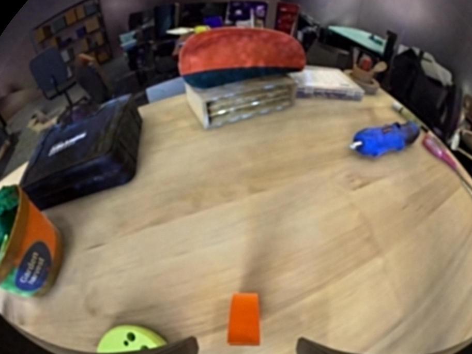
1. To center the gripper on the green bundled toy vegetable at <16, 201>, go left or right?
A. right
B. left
B
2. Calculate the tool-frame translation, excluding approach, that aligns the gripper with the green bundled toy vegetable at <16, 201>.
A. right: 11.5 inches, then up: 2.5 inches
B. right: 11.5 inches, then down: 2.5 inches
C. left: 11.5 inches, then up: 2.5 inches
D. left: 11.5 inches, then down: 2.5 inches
C
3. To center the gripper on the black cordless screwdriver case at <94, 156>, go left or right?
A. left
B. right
A
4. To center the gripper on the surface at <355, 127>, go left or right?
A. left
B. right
B
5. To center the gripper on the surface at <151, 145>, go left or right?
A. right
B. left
B
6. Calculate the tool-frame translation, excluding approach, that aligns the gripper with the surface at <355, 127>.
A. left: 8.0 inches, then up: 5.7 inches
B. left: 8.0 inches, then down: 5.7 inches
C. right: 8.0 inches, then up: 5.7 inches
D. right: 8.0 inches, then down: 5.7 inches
C
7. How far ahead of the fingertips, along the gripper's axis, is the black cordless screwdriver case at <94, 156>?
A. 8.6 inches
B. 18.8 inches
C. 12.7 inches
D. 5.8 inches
D
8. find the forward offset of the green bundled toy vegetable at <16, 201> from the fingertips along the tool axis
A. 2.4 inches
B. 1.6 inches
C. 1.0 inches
A
